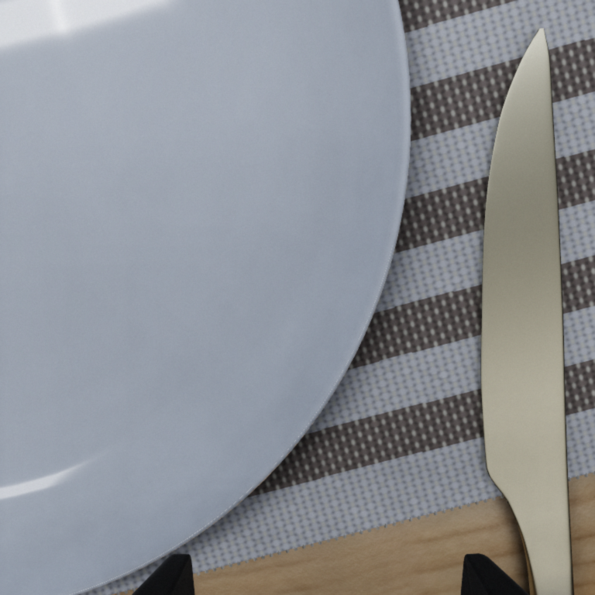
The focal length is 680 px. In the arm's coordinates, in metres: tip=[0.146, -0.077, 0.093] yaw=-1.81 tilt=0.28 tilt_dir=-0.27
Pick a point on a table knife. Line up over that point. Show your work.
Table knife: at (517, 320)
Going straight down, the gripper lands at: (320, 467)
Offset right in the picture ≈ 0.043 m
Offset up in the picture ≈ 0.033 m
Picture right, in the arm's axes = (cos(yaw), sin(yaw)) = (cos(-1.81), sin(-1.81)) = (-0.237, -0.972)
Picture up, in the arm's axes = (-sin(yaw), cos(yaw)) = (0.972, -0.237)
Move = offset right × picture right + offset up × picture up = 0.043 × (-0.237, -0.972) + 0.033 × (0.972, -0.237) = (0.022, -0.050) m
Target = tip + move = (0.146, -0.077) + (0.022, -0.050) = (0.168, -0.127) m
Distance to move = √(0.022² + (-0.050)²) = 0.055 m
Lined up before moving (within 0.02 m)? 0.055 ≥ 0.02, so no
